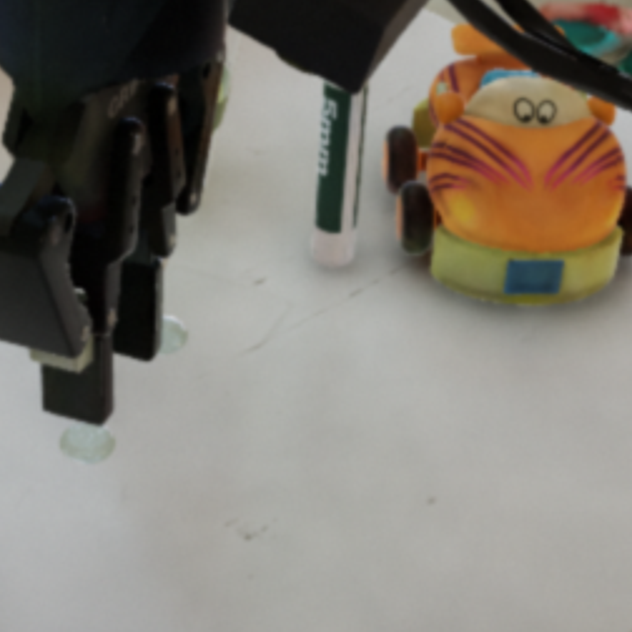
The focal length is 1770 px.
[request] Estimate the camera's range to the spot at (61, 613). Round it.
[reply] 0.54 meters
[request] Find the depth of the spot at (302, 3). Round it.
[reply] 0.41 meters
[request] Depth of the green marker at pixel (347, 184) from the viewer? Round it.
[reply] 0.68 meters
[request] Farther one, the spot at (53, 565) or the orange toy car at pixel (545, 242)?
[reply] the orange toy car at pixel (545, 242)
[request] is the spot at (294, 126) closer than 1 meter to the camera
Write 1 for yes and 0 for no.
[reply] 1
